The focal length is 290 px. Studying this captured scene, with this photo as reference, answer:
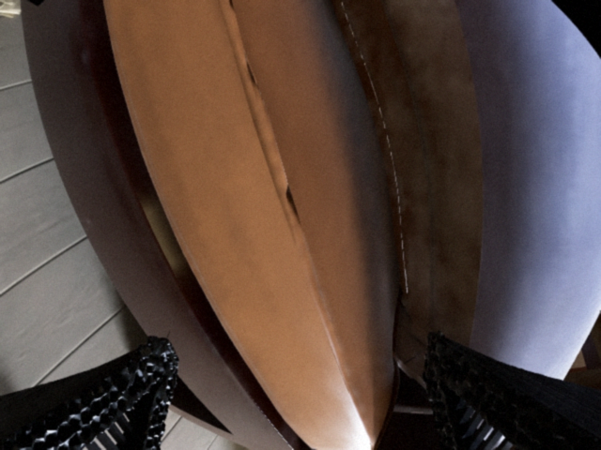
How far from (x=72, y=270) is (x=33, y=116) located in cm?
28.2

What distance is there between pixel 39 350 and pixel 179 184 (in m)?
0.477

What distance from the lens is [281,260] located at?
0.139 metres

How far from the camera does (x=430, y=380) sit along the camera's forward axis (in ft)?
0.282

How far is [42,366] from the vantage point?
1.025 ft

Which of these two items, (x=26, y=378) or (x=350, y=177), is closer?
(x=350, y=177)

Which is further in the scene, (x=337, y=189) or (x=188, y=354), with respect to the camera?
(x=188, y=354)

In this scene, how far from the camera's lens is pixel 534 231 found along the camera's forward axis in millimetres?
98

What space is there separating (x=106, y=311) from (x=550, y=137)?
0.625 meters

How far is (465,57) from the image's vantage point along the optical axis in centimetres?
21.8

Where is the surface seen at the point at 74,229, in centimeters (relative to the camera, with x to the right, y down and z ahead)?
(-40.0, 0.7, 40.9)

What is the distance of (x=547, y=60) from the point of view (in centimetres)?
6.5

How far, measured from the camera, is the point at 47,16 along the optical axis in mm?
116

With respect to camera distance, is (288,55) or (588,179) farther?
(288,55)

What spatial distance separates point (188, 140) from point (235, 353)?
18.1 centimetres

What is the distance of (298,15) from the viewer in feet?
0.525

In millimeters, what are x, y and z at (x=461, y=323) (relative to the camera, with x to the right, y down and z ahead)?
(244, 150, 378)
